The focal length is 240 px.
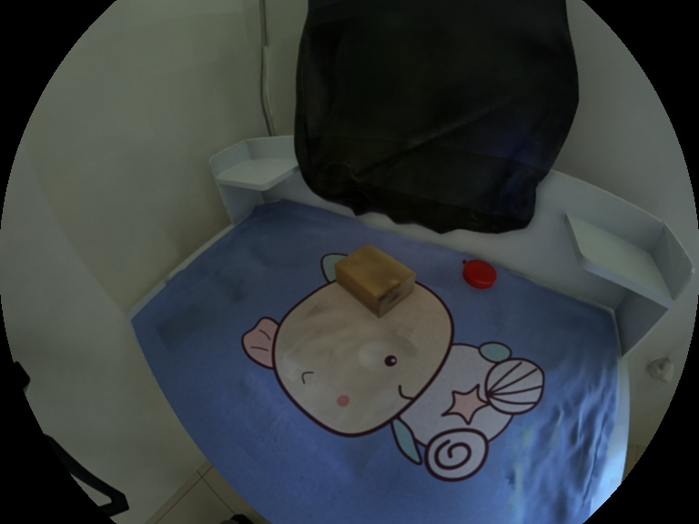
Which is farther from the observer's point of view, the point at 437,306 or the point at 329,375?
the point at 437,306

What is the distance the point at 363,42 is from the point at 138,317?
570mm

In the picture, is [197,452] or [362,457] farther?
[197,452]

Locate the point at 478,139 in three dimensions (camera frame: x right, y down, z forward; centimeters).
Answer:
(14.9, -14.2, 22.8)

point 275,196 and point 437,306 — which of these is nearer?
point 437,306

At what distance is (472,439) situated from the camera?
0.165 meters

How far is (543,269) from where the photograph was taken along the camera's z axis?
0.912 feet

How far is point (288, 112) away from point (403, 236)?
387mm

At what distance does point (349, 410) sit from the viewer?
0.681 feet

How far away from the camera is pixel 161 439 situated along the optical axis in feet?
1.510

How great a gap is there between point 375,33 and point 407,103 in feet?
0.352

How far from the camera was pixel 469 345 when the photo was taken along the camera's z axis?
0.243 metres

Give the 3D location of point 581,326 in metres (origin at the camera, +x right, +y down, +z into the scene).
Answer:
(0.323, 0.090, 0.218)

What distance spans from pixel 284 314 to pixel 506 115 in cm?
36.8

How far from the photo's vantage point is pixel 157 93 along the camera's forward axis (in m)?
0.281

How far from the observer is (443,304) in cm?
29.2

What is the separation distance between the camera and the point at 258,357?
0.261 meters
